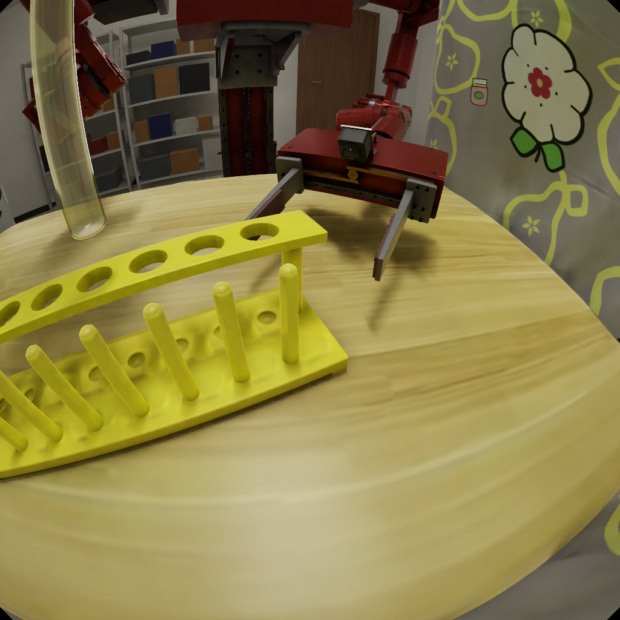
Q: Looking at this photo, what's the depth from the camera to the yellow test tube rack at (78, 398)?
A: The image puts the yellow test tube rack at (78, 398) at a depth of 11.4 cm.
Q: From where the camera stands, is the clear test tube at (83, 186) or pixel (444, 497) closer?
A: In the comparison between the clear test tube at (83, 186) and pixel (444, 497), the closer to the camera is the clear test tube at (83, 186).
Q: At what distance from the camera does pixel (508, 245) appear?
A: Seen from the camera, pixel (508, 245) lies at a depth of 34.5 cm.
